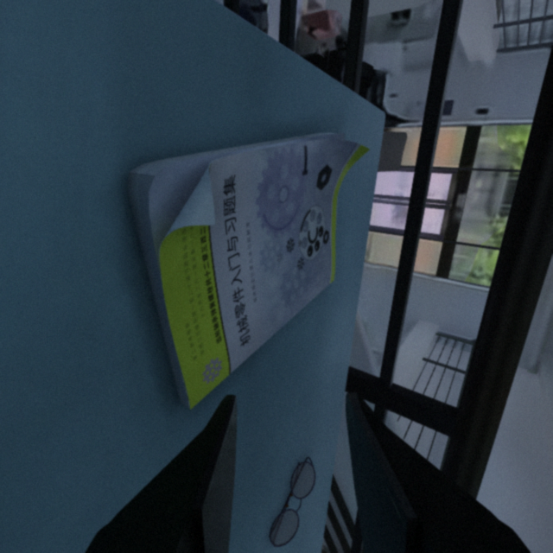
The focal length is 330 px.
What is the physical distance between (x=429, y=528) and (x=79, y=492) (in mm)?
229

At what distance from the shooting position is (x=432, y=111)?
2.101 feet

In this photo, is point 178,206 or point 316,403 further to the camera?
point 316,403

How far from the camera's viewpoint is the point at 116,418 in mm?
228

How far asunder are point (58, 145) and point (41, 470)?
18.3 cm

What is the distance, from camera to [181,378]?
0.835 feet

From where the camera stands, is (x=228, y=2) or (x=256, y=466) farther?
(x=228, y=2)

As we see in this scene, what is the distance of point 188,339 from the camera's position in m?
0.246

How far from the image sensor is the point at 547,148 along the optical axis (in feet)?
1.817

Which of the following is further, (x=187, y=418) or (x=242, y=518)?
(x=242, y=518)

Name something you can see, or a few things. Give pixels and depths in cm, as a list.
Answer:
- white paperback book (228, 264): 26.5 cm
- thin framed eyeglasses (280, 525): 49.8 cm

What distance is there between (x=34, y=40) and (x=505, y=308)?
0.755m

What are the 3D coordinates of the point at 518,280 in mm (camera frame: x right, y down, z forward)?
(450, 7, 618)

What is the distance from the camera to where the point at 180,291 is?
0.749ft

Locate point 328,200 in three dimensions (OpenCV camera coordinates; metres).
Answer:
(0.061, -0.089, 0.384)

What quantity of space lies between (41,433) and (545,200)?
0.742m

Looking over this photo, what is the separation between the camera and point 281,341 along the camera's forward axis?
0.400 meters

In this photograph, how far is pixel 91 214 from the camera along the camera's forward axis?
185 millimetres
